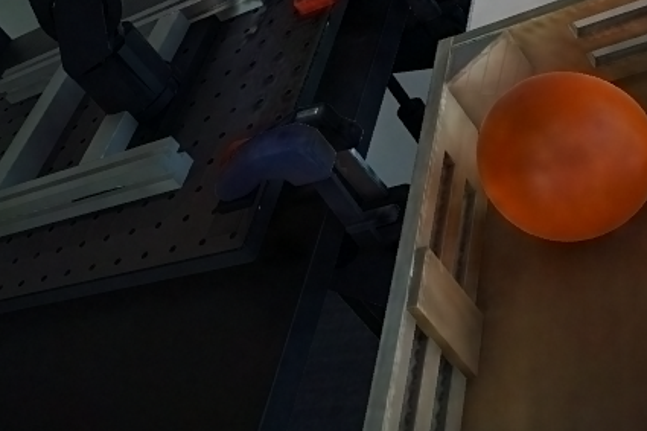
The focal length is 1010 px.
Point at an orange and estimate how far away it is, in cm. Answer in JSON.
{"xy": [551, 124], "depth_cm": 39.0}
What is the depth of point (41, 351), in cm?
67.1
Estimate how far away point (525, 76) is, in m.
0.499
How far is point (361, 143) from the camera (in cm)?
64.6
